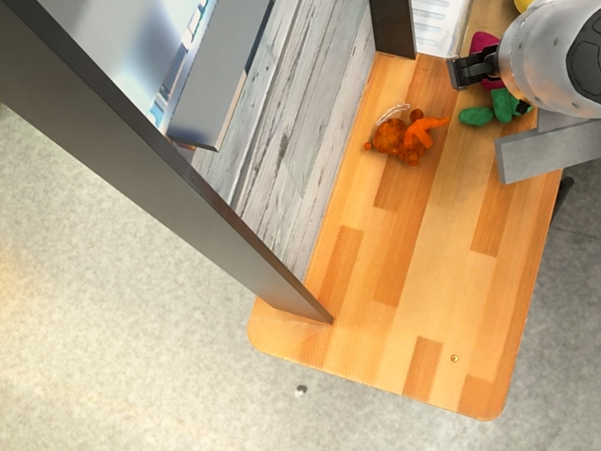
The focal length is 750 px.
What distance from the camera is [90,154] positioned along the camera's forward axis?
381 millimetres

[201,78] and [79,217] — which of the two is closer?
[201,78]

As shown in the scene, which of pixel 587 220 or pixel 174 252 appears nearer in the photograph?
pixel 587 220

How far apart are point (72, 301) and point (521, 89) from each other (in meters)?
1.14

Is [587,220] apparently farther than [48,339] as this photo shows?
No

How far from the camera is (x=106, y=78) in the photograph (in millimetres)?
283

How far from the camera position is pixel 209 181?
497mm

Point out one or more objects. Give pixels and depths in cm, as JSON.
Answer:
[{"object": "orange toy", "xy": [418, 135], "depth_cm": 83.6}]

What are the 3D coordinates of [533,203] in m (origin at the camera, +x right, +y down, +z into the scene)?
(0.261, -0.024, 0.838)

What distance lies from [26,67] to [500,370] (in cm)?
64.6

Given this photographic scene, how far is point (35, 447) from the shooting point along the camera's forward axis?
1.44 meters

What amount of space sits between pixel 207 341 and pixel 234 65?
3.562 ft

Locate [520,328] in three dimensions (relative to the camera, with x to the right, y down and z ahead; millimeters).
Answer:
(237, 111, 805)

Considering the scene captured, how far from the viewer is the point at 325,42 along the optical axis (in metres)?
0.69

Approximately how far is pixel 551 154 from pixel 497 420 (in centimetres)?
79.6

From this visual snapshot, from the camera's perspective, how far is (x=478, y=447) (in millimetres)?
1317

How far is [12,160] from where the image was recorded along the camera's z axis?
1.61 m

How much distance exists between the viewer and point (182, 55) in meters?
0.41
